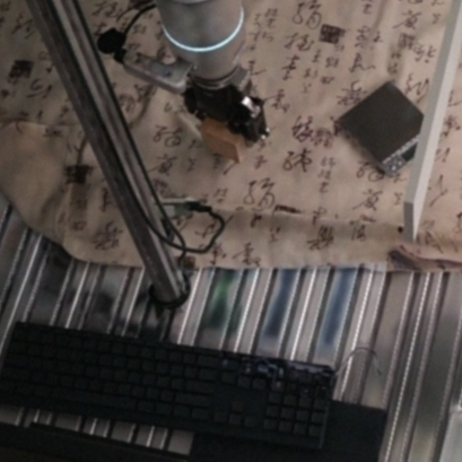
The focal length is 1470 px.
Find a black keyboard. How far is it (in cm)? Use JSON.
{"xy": [201, 394], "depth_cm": 199.6}
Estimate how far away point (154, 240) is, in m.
1.836
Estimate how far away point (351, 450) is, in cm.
197.7
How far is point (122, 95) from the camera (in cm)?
221.5
